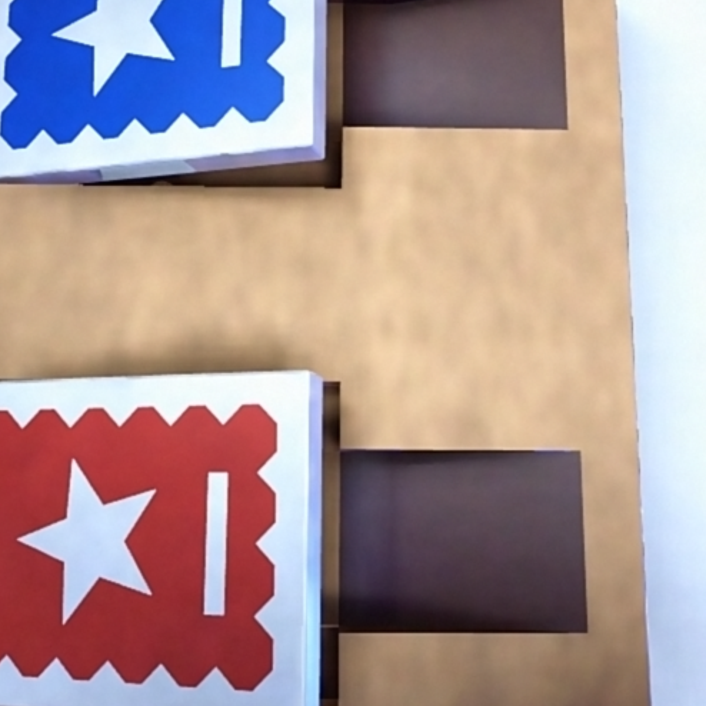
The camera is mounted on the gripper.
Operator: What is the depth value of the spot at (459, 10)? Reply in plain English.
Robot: Maybe 8.9 cm.
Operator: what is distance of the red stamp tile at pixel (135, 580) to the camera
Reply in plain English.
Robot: It's 7.3 cm away.
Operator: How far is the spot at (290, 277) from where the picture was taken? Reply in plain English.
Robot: Somewhere near 8.2 cm.
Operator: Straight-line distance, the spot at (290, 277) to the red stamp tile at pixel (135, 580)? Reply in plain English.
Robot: Straight line: 2.8 cm.
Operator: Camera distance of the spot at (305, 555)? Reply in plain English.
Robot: I'd estimate 6.9 cm.
